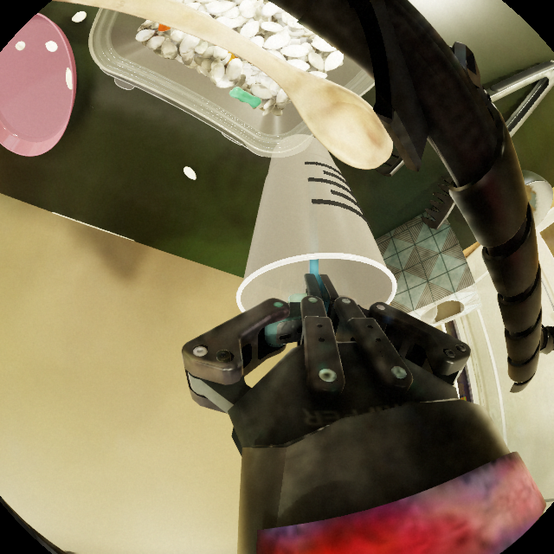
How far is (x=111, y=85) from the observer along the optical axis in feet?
0.490

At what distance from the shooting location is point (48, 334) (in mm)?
216

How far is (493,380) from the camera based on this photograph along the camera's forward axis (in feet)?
3.588

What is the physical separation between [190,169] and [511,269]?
0.287 metres

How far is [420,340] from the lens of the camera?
0.332 feet

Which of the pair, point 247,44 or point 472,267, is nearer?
point 247,44

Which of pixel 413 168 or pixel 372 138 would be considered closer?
pixel 413 168

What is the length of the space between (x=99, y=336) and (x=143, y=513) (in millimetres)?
247

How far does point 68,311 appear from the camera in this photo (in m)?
0.247

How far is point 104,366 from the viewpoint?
24.8 cm

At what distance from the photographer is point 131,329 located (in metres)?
0.293

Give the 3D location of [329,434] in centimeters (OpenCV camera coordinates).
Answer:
(1.0, 2.9, 3.9)

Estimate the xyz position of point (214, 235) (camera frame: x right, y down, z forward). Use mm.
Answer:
(-92, -60, 349)

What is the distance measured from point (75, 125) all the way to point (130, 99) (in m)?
0.084

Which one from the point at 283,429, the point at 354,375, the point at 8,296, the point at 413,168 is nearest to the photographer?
the point at 413,168

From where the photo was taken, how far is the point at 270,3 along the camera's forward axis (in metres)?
0.093

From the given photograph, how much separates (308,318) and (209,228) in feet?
0.896
